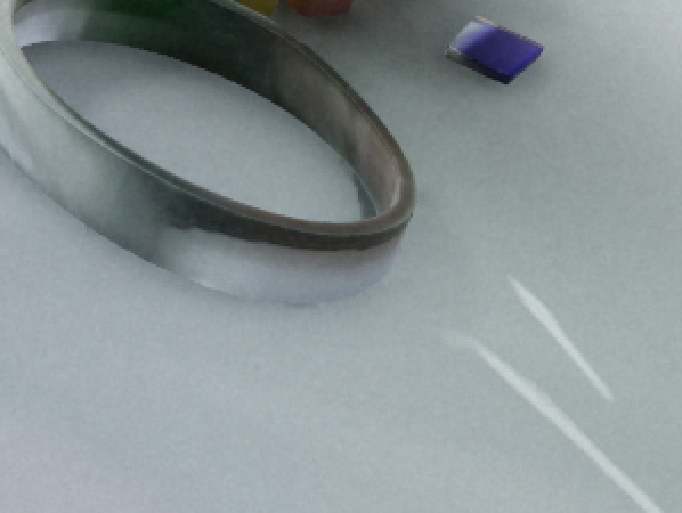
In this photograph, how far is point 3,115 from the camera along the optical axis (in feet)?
1.233

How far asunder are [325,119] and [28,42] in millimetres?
66

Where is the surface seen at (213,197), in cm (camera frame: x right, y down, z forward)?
(-2.4, -1.1, 36.3)

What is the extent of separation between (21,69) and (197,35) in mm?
63

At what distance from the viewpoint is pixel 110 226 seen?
36.9 centimetres

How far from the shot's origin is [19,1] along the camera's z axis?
1.285ft

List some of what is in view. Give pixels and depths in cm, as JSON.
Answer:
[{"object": "grey tape roll", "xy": [272, 55], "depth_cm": 42.6}]

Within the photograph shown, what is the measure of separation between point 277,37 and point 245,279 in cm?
7.4

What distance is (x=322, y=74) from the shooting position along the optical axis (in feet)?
1.387

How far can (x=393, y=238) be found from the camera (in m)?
0.387

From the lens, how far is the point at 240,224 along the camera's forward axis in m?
0.363

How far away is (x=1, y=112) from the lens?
1.235ft

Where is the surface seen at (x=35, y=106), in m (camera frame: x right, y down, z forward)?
(-0.057, -0.028, 0.368)

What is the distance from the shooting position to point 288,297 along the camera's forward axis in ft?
1.237
